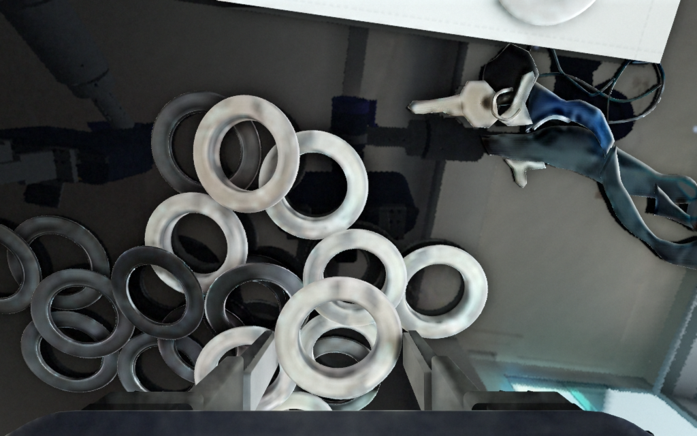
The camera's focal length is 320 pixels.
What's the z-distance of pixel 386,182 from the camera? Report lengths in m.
0.201 m
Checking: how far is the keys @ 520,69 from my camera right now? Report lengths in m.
0.179 m
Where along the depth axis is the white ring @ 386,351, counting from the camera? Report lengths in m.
0.165 m
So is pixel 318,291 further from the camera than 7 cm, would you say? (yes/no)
yes
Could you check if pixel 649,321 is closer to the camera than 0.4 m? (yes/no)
yes
